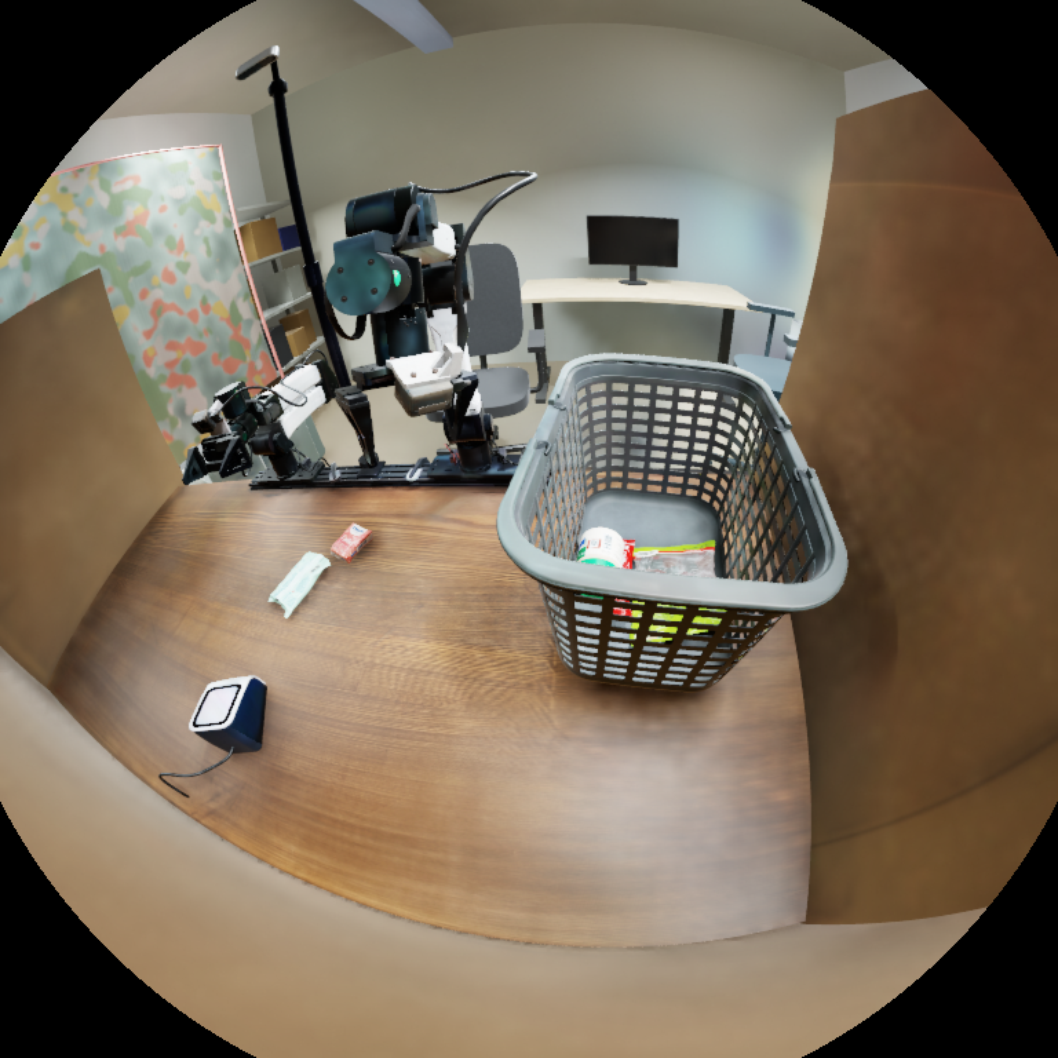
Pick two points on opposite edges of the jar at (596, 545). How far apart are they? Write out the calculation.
Real span ≈ 6.3 cm
Edges: (580, 543), (624, 549)
Apparent span = √((624 - 580)² + (549 - 543)²) = 44 px
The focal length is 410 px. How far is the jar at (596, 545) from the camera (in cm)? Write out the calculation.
Distance = focal length · real span / apparent span = 410 · 6.3 / 44 = 58.7 cm
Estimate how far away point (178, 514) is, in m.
0.89
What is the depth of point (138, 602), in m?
0.66
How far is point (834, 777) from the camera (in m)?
0.31
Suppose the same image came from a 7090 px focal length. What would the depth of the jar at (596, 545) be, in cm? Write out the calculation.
Distance = focal length · real span / apparent span = 7090 · 6.3 / 44 = 1015.2 cm
